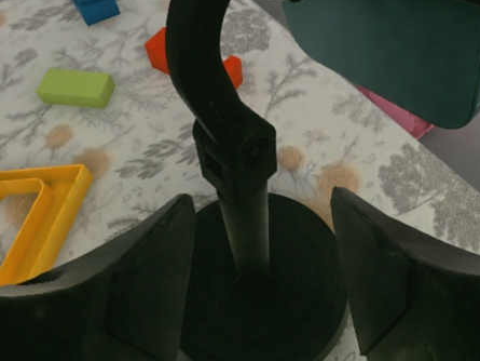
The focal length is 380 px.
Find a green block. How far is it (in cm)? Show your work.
Pixel: (86, 88)
Edges: (73, 105), (77, 70)
Size in the image = sqrt((77 - 73)^2 + (105 - 70)^2) = 35 px
Actual size ≈ 2.9 cm
Distance from the camera = focal length * actual size / size in the image = 380 * 2.9 / 35 = 31.5 cm
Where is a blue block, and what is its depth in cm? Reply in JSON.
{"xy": [96, 11], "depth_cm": 34.4}
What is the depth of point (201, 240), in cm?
22.6
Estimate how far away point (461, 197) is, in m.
0.263
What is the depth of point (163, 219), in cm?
11.6
